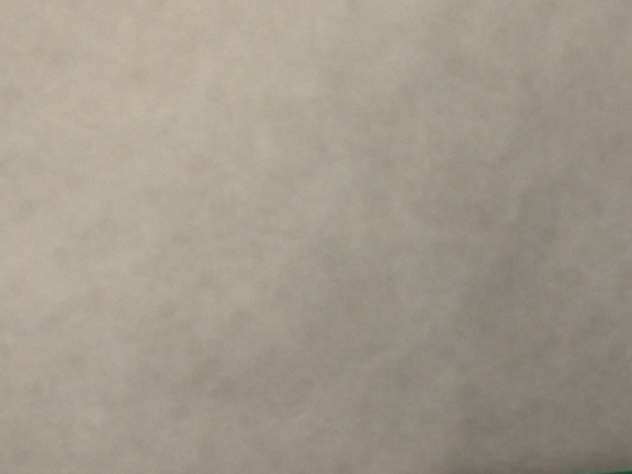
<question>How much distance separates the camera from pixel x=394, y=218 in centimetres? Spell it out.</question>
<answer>eighteen centimetres</answer>
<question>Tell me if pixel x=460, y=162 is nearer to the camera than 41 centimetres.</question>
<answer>yes</answer>
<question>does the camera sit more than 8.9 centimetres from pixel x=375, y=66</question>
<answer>yes</answer>
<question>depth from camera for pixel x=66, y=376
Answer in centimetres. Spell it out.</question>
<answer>eighteen centimetres</answer>
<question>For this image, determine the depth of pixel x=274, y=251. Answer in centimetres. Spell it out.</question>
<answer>eighteen centimetres</answer>
